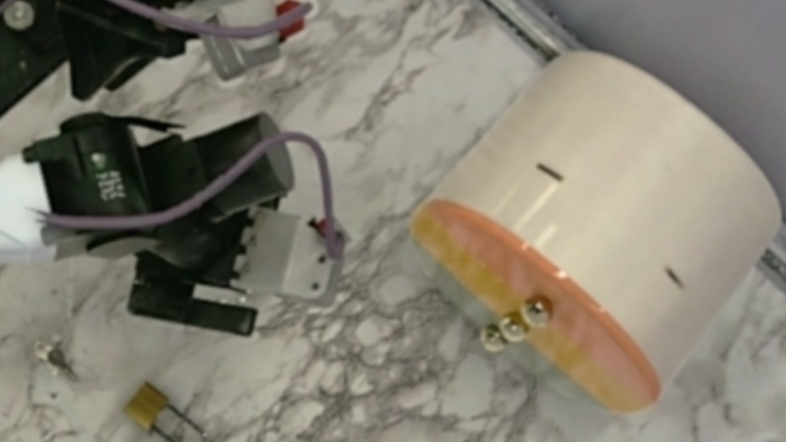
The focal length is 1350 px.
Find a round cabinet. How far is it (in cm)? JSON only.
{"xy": [600, 245], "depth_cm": 94.7}
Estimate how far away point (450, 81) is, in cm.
124.9
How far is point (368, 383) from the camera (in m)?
1.15
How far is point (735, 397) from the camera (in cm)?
117.8
